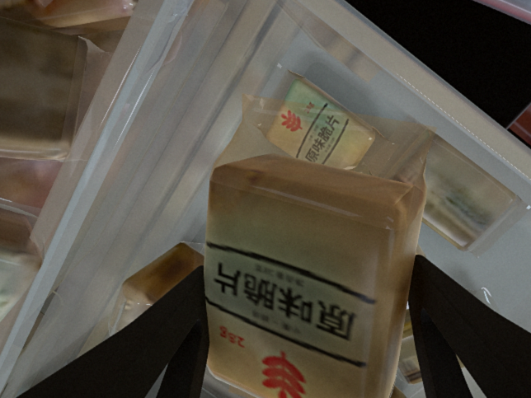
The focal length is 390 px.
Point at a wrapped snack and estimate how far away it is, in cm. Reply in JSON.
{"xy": [291, 201], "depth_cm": 8.7}
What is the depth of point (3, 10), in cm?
15.0
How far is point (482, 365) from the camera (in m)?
0.067
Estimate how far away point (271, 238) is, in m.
0.092
